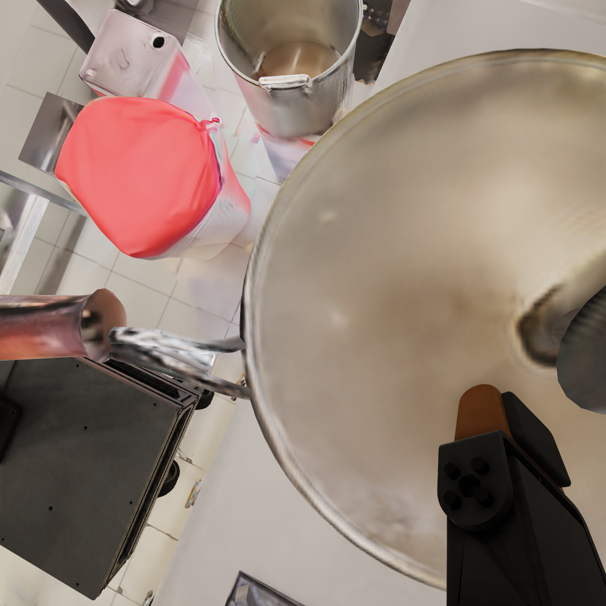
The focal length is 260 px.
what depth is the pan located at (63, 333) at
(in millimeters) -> 104 millimeters
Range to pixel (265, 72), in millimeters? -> 712 millimeters
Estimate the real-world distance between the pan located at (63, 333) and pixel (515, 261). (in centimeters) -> 18.8 centimeters
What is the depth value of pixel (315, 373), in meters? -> 0.128 meters
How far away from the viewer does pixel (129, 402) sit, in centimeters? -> 67.3 centimeters
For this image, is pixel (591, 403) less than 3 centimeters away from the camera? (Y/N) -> N
